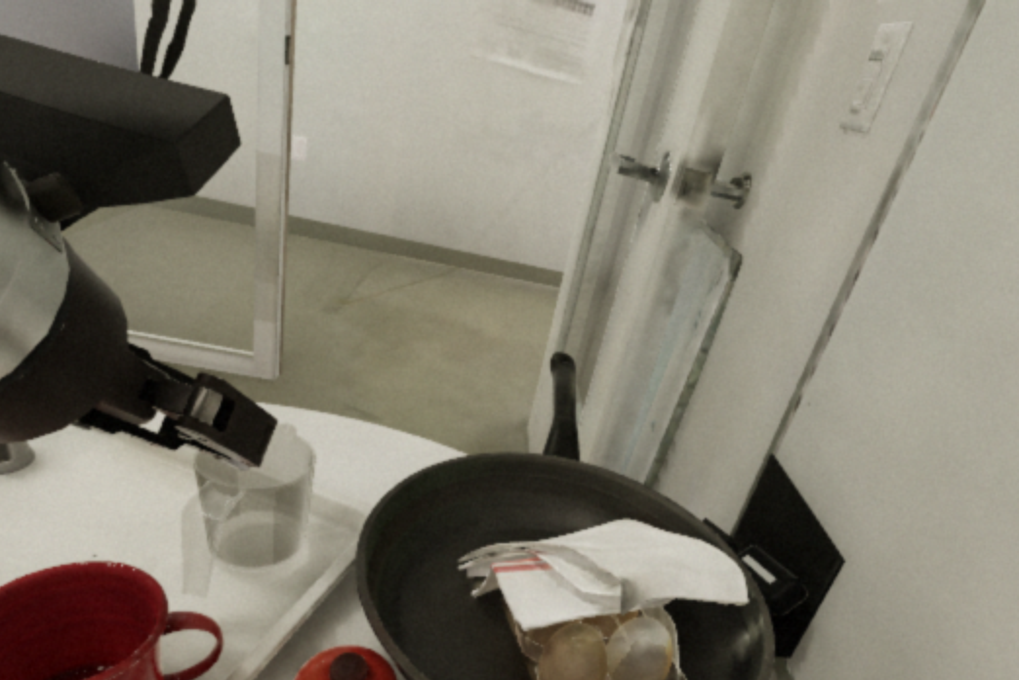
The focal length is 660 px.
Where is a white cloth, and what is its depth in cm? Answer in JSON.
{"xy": [621, 579], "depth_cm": 39.2}
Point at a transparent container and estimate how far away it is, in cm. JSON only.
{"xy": [223, 505], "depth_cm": 43.8}
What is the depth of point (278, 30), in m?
1.727
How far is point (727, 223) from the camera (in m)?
1.189
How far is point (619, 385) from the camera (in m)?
1.193
